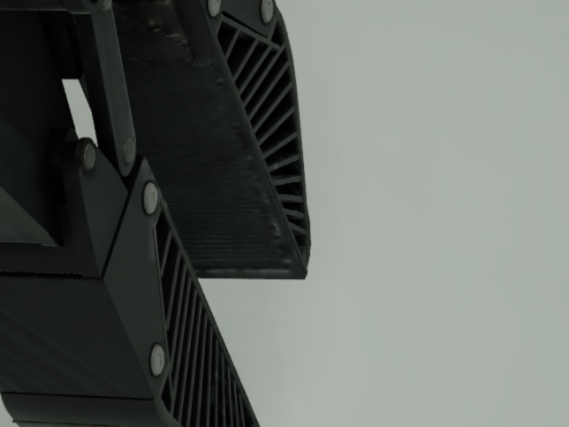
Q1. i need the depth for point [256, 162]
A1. 0.576 m

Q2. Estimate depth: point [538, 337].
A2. 0.707 m

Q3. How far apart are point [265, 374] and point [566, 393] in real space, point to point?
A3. 0.059 m

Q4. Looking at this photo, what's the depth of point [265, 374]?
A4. 0.697 m

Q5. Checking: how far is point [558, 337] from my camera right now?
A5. 0.707 m

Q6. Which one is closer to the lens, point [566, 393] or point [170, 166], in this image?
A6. Point [170, 166]

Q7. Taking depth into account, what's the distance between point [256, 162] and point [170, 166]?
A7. 0.015 m

